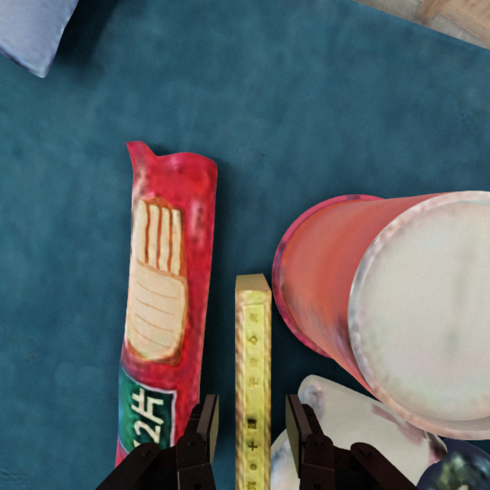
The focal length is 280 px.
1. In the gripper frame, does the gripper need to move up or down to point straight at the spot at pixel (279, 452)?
Down.
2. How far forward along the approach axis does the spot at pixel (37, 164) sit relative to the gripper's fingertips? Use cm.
Approx. 4.3 cm.
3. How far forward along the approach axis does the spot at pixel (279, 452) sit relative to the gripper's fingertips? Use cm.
Approx. 2.3 cm.
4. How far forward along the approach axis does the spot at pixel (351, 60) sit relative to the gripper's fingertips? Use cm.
Approx. 4.4 cm.
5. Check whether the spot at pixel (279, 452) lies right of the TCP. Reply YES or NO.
YES.
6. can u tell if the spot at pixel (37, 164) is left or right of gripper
Left.
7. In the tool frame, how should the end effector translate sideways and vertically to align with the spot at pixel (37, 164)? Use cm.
Left by 15.7 cm, up by 15.9 cm.
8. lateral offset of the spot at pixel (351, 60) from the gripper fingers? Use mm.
Right by 75 mm.
